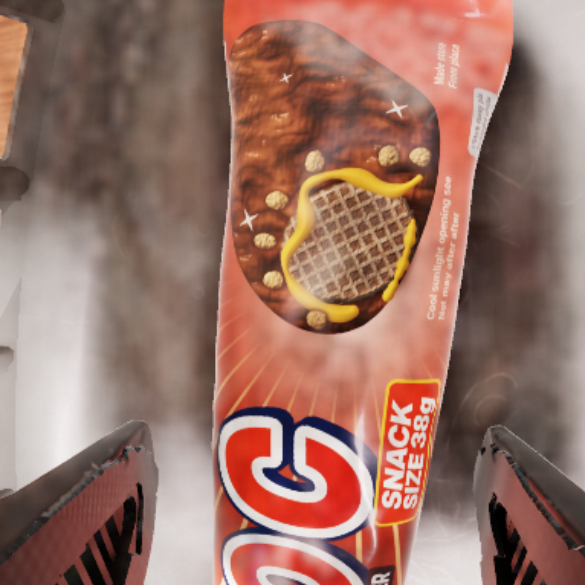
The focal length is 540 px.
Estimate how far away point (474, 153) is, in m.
0.076
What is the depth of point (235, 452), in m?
0.089
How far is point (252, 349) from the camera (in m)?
0.084
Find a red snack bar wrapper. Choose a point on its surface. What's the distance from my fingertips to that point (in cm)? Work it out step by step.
Where the fingertips would meet: pixel (320, 462), depth ≈ 9.8 cm
Red snack bar wrapper: pixel (335, 40), depth ≈ 7.8 cm
Ahead = object depth - fingertip depth = 7.8 - 9.8 = -2.0 cm
Right of the fingertips ≈ 0.2 cm
Down from the fingertips ≈ -7.0 cm
Straight-line distance = sqrt(ahead^2 + right^2 + down^2) = sqrt((-2.0)^2 + 0.2^2 + (-7.0)^2) = 7.3 cm
